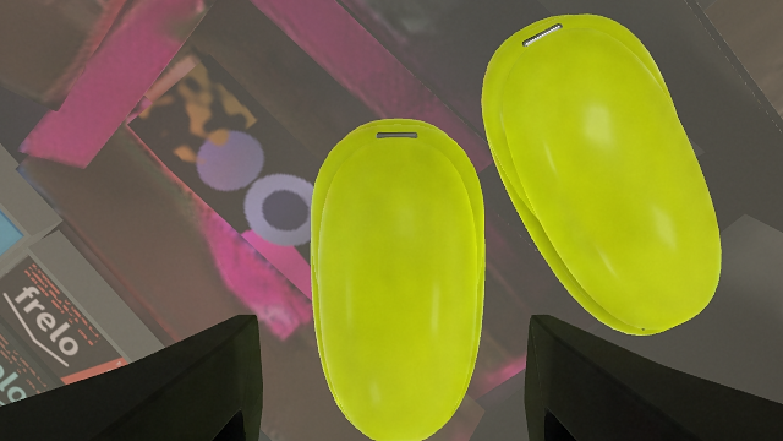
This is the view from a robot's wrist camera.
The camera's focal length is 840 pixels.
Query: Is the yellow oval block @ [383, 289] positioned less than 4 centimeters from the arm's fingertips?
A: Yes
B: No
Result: A
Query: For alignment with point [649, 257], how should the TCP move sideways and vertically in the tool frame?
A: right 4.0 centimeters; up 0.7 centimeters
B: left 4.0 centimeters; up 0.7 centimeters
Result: A
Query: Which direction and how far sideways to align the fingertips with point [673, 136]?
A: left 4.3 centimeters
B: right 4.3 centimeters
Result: B
